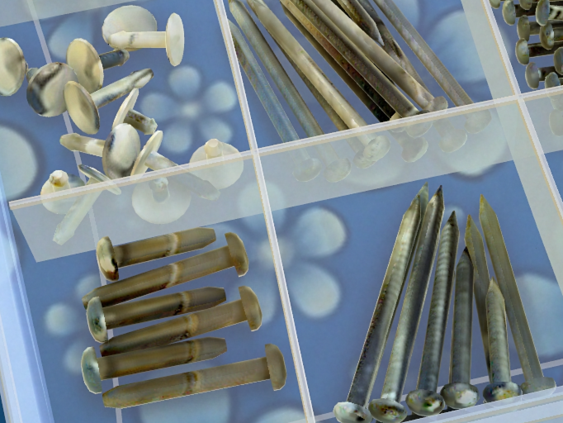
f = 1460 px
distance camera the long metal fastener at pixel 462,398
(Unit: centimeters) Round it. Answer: 30 cm
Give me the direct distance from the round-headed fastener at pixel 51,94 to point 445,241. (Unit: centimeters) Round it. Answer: 10 cm
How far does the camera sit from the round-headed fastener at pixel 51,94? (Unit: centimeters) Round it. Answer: 35 cm
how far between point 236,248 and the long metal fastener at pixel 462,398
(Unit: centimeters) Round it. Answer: 6 cm
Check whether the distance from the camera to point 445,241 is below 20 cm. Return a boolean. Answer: false
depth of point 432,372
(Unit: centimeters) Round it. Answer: 30 cm
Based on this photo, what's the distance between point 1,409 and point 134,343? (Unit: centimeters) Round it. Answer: 3 cm
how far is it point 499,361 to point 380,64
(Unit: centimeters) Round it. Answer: 8 cm
